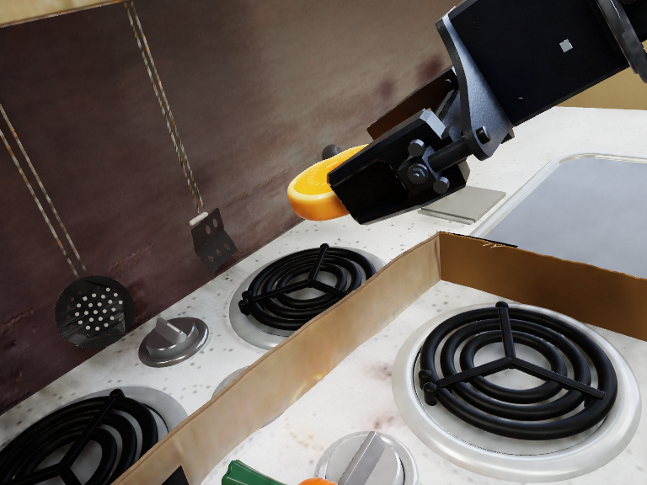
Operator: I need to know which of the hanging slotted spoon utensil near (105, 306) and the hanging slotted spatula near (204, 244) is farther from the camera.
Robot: hanging slotted spatula
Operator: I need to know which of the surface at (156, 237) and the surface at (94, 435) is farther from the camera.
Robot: surface at (156, 237)
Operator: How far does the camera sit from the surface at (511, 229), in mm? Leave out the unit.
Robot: 427
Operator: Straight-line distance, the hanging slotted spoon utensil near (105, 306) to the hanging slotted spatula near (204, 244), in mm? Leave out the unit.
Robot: 86
